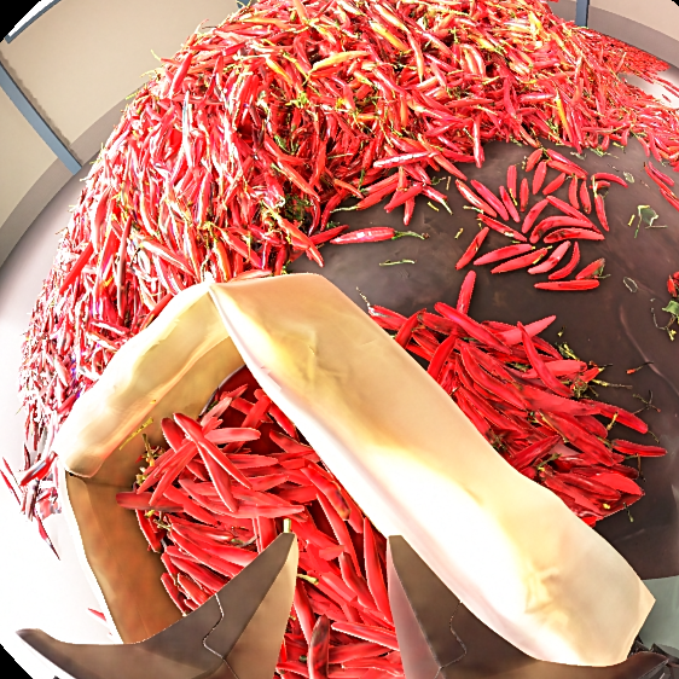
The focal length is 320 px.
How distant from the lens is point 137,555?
26.2cm

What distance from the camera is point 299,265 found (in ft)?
1.835

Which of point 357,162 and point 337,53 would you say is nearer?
point 337,53

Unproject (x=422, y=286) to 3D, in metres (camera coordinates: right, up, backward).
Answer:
(0.126, 0.080, -0.474)

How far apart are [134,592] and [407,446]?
338 mm

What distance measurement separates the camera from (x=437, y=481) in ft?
0.488

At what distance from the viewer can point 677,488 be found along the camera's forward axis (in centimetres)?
22.9

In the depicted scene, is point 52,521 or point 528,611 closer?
point 528,611

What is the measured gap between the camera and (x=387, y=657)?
15.5cm

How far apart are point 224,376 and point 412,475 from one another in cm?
24.4

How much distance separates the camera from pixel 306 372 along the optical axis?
205 mm

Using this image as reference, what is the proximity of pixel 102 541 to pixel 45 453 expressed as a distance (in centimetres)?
22.5

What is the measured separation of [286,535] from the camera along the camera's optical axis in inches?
3.17

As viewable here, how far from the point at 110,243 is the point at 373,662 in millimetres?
743

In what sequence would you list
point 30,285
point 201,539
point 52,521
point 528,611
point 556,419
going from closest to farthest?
1. point 528,611
2. point 201,539
3. point 556,419
4. point 52,521
5. point 30,285

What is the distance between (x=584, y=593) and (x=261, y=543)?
25.4cm

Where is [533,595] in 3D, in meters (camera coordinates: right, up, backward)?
(0.103, -0.140, -0.112)

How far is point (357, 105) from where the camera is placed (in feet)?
1.615

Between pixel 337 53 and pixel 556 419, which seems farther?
pixel 337 53

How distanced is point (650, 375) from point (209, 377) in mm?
590

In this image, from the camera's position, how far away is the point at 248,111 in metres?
0.423

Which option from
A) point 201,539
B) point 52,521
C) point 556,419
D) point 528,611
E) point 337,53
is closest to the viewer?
point 528,611

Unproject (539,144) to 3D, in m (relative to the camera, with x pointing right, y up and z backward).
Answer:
(0.450, 0.451, -0.539)
